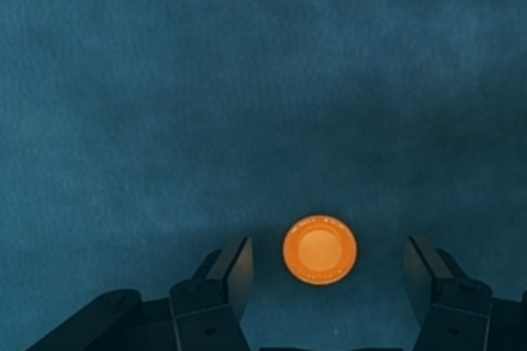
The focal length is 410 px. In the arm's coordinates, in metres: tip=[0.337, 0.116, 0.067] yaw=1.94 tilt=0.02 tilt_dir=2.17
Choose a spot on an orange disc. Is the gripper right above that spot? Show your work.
Orange disc: pixel (313, 263)
Going straight down, the gripper lands at: (327, 250)
Error right in the image ≈ -0.006 m
Error up in the image ≈ -0.006 m
Image right, in the arm's axes = (cos(yaw), sin(yaw)) = (cos(1.94), sin(1.94)) = (-0.361, 0.933)
Image up, in the arm's axes = (-sin(yaw), cos(yaw)) = (-0.933, -0.361)
Move = error right × image right + error up × image up = -0.006 × (-0.361, 0.933) + (-0.006) × (-0.933, -0.361) = (0.008, -0.003) m
Goal = tip + move = (0.337, 0.116) + (0.008, -0.003) = (0.345, 0.113) m
Distance to move = √(0.008² + (-0.003)²) = 0.009 m
Lined up (within 0.02 m)? 0.009 < 0.02, so yes
